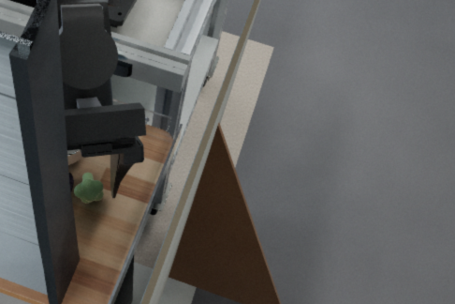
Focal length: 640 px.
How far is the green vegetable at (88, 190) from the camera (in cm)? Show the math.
Actual size: about 2.9 cm
Edges: (80, 199), (98, 180)
Size in the image = sqrt((98 - 80)^2 + (199 - 180)^2) = 26 px
Distance from the camera = focal length * actual size / size in the image = 640 * 2.9 / 26 = 71.4 cm
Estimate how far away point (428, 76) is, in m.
1.630
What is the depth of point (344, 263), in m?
1.305
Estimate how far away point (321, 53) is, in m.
1.640
